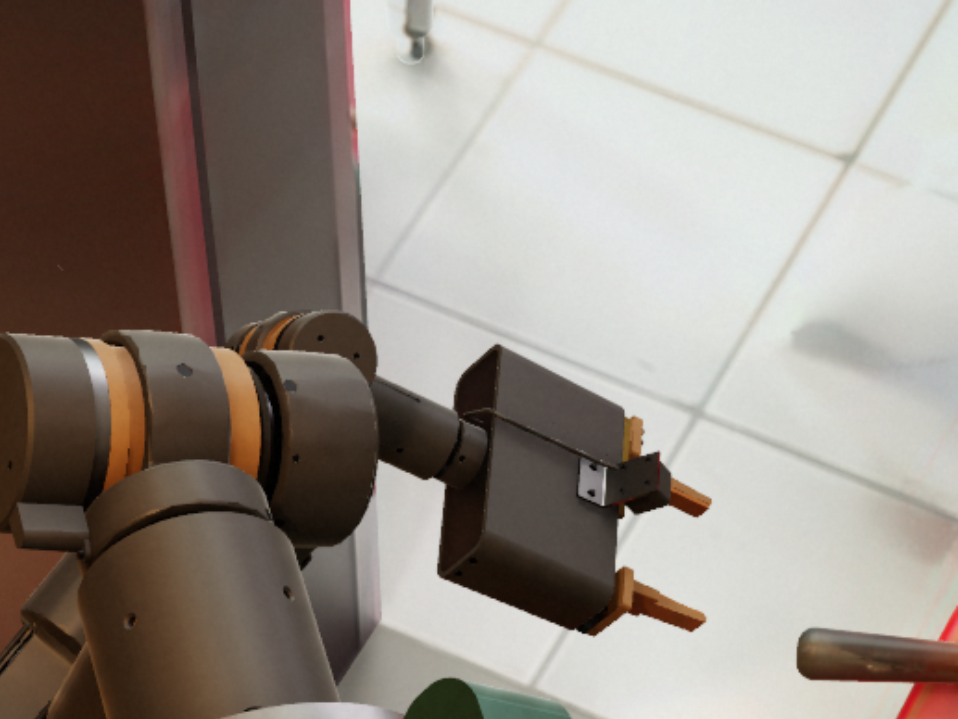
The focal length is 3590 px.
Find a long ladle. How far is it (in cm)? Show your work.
Position in the image: (920, 656)
Endpoints: (875, 681), (879, 633)
Span in the image = sqrt((879 - 875)^2 + (681 - 633)^2) = 48 px
Actual span: about 2.8 cm
Depth = focal length * actual span / span in the image = 3590 * 2.8 / 48 = 209.4 cm
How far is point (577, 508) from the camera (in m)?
1.993
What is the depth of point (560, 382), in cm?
203.1
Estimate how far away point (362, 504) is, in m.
1.549
